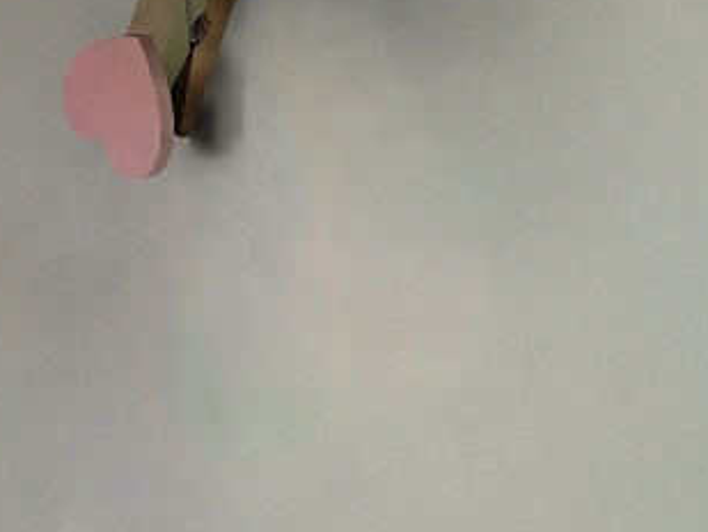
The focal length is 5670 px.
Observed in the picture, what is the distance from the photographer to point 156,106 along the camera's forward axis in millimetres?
694

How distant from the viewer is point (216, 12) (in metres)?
0.697

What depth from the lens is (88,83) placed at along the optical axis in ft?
2.305

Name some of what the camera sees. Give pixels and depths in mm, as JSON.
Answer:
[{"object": "pink heart clothespin clip", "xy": [134, 83], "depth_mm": 696}]

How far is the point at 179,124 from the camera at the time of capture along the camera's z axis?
705 mm

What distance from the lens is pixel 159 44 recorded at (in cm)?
69.5

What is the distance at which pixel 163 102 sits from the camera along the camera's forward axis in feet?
2.277

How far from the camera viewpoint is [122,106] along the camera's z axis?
698 millimetres
